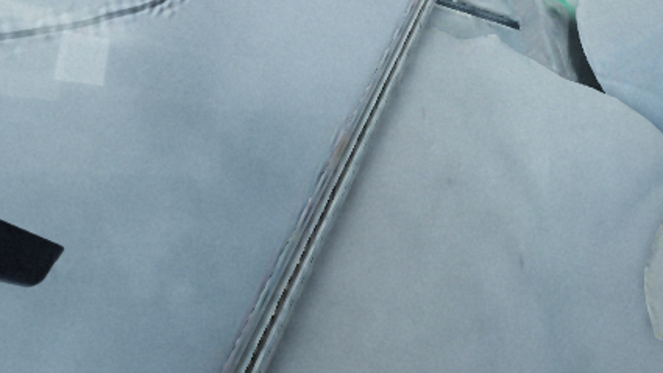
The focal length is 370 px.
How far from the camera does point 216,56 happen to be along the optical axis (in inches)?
6.33

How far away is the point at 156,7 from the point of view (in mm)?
157

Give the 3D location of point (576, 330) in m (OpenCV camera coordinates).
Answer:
(0.152, 0.086, 0.215)

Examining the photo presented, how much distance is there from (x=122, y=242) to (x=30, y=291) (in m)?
0.025

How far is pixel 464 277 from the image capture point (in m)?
0.195

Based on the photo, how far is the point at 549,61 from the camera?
0.252 m

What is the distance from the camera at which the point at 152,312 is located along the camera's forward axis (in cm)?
13.2

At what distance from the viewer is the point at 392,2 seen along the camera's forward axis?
20.9 centimetres

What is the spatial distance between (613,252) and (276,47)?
24.9cm

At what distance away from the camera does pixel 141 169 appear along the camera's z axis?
5.53 inches

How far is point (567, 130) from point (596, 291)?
0.106 metres

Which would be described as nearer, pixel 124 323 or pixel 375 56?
pixel 124 323

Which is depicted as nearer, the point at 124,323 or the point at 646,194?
the point at 124,323

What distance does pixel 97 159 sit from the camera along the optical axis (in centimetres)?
13.6

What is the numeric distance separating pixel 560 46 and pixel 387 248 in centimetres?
21.9

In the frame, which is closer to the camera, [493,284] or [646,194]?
[493,284]

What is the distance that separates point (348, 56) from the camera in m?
0.187

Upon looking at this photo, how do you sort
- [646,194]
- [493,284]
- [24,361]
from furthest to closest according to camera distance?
[646,194] → [493,284] → [24,361]

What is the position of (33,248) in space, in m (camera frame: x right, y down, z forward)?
(-0.043, 0.009, 0.061)

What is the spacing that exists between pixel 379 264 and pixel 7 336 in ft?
0.427

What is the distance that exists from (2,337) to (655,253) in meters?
0.333

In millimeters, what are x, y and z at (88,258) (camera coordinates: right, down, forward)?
(-75, 21, 129)

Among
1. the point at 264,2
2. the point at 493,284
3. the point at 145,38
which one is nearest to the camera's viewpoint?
the point at 145,38
